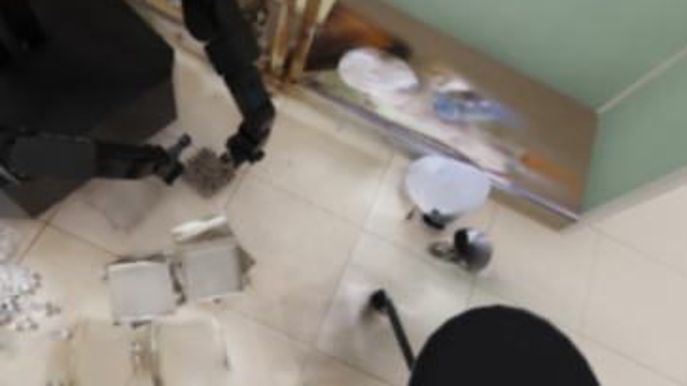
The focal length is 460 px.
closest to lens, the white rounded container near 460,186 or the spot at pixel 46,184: The spot at pixel 46,184
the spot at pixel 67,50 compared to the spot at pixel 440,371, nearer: The spot at pixel 440,371
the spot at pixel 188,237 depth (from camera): 121.6 cm
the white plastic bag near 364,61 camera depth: 145.8 cm
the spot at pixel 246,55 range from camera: 109.9 cm
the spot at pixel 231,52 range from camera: 107.3 cm
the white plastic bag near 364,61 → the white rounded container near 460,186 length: 48.7 cm
